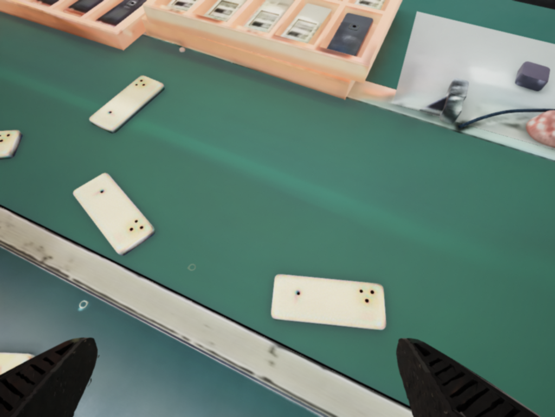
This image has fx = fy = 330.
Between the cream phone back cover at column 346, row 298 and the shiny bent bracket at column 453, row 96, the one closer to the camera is the cream phone back cover.
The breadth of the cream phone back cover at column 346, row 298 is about 0.050 metres.
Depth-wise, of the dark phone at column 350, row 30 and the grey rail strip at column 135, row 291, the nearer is the grey rail strip.
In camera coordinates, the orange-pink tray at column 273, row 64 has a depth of 0.547 metres.
